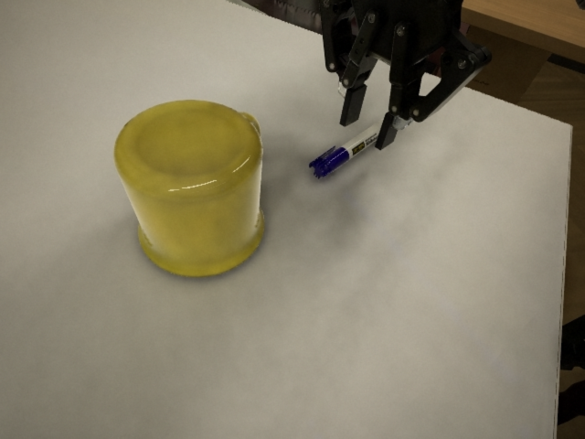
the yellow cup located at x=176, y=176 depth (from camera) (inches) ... 7
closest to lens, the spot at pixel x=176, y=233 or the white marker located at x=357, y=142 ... spot at pixel x=176, y=233
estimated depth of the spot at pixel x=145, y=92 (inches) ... 15
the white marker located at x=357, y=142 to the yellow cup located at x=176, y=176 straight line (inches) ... 8
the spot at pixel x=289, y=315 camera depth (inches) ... 9
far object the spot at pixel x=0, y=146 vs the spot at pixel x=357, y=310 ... spot at pixel x=0, y=146
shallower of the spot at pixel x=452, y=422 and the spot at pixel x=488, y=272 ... spot at pixel x=452, y=422
